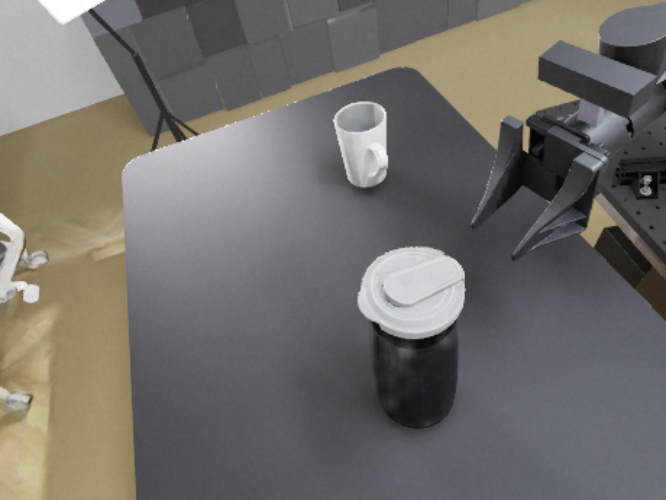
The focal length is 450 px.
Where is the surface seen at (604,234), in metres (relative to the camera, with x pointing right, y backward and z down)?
(0.665, -1.118, -0.039)

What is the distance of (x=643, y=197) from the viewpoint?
0.69 meters

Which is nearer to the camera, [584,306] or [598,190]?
[598,190]

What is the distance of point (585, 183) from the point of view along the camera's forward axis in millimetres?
401

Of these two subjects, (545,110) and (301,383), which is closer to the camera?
(301,383)

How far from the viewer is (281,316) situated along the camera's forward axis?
0.66m

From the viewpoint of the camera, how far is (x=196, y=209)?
833mm

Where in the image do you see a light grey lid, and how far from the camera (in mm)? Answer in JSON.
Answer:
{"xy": [420, 303], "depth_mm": 368}

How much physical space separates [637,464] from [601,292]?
216 millimetres

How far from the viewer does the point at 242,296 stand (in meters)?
0.69

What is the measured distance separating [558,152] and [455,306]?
0.624 feet

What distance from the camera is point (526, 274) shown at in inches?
25.21

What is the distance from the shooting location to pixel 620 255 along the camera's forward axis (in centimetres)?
108.0

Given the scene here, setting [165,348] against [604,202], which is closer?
[165,348]

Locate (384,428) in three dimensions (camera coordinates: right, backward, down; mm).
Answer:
(61, -538, 214)

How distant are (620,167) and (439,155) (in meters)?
0.28

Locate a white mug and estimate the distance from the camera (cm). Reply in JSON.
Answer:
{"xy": [361, 163], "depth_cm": 74.8}

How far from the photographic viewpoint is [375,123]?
76.6 centimetres

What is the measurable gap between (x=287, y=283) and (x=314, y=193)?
0.647 feet
